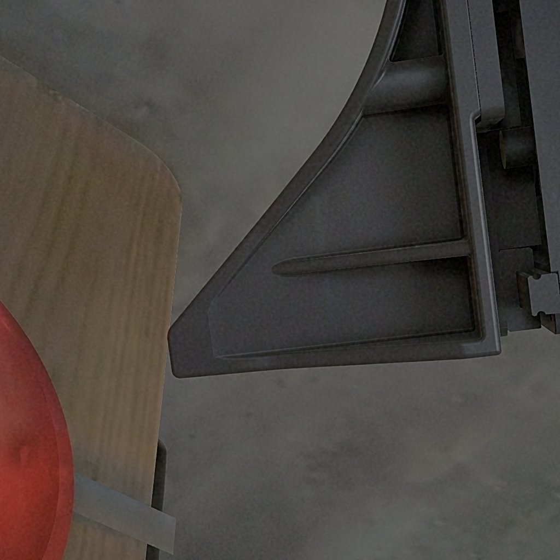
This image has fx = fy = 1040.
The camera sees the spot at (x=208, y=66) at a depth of 0.523 meters.
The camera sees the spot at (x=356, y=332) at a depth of 0.248 meters.
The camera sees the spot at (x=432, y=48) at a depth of 0.241 meters.
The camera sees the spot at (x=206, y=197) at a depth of 0.577 meters.
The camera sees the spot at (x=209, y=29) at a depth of 0.509 meters.
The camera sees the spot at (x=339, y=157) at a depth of 0.246 meters.
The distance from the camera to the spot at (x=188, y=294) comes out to 0.624 meters.
